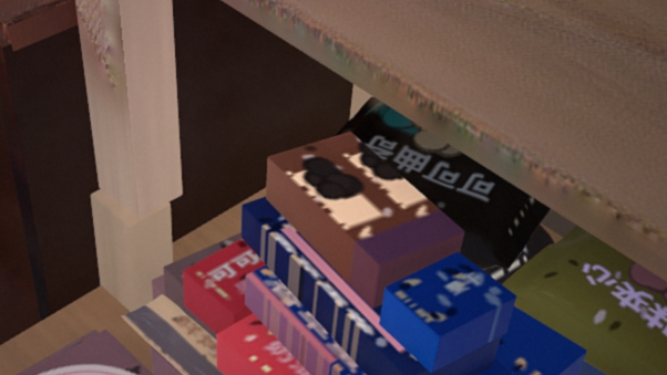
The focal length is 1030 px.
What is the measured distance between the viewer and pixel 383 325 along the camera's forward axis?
0.497 meters

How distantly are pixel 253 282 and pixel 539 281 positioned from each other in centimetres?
20.5

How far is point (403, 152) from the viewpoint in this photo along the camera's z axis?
0.749 metres

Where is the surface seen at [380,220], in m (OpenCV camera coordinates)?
(0.023, 0.017, 0.516)

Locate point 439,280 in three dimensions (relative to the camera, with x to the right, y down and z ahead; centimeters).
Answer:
(5.0, 4.4, 48.8)

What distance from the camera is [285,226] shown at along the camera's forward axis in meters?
0.562

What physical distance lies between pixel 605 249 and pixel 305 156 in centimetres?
24.0

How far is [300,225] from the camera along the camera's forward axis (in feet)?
1.809

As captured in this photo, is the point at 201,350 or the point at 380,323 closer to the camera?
the point at 380,323

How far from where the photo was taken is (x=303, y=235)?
0.553m

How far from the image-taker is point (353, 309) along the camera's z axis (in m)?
0.510

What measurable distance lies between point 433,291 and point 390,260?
0.026 meters

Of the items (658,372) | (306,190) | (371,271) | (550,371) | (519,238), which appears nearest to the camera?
(371,271)

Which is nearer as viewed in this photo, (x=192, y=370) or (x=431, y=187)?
(x=192, y=370)

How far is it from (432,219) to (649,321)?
8.08 inches

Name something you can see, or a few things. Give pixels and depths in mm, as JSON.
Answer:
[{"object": "small brown carton", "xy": [385, 246], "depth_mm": 501}, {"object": "red snack carton", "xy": [264, 370], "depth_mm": 547}, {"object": "small blue carton", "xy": [423, 308], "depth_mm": 473}]

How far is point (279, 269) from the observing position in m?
0.560

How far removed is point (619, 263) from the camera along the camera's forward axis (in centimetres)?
68.0
